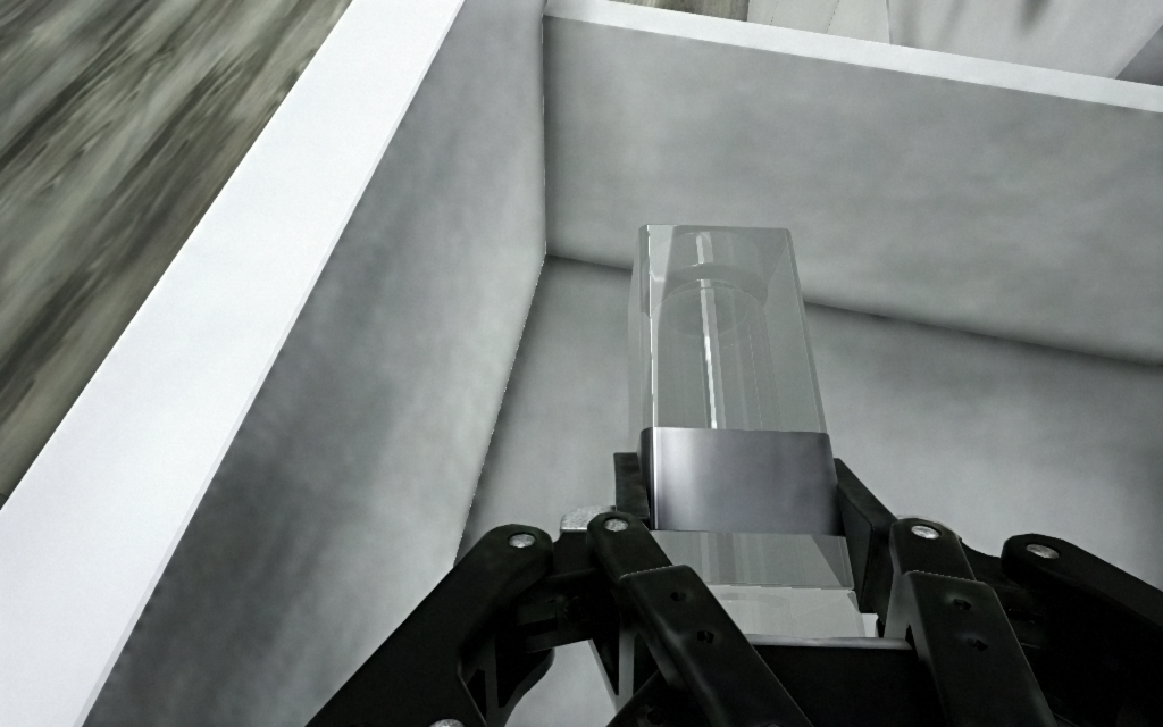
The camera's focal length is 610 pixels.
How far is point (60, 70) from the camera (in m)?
1.332
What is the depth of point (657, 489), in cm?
14.4
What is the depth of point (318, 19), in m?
1.462
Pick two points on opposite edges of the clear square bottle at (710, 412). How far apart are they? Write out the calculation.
True size ≈ 5.2 cm
Edge pixels: (629, 426), (820, 395)
Apparent size = √((820 - 629)² + (426 - 395)²) = 193 px
